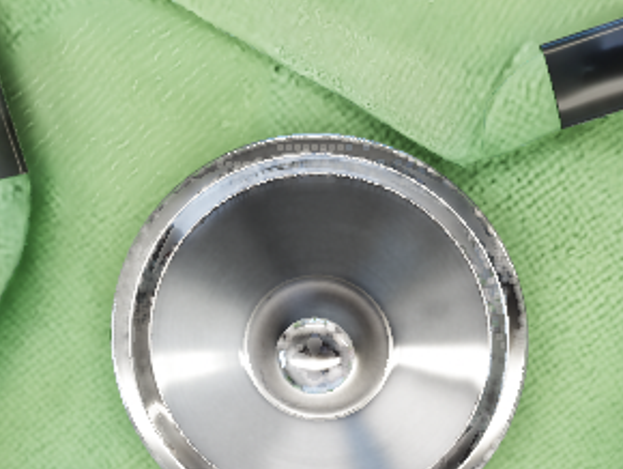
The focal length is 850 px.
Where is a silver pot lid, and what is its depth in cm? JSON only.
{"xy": [291, 310], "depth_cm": 19.6}
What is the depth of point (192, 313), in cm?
19.9
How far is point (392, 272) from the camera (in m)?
0.195
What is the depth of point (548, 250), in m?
0.200
